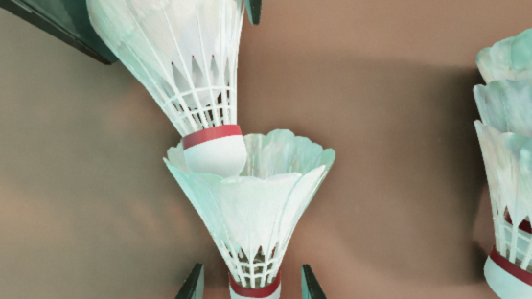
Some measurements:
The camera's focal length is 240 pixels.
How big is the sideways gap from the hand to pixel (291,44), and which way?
Right: 0.021 m
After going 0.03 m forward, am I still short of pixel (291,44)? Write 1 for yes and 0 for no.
1
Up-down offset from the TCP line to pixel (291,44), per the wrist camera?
Up: 0.112 m
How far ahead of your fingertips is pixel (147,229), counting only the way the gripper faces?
~0.017 m
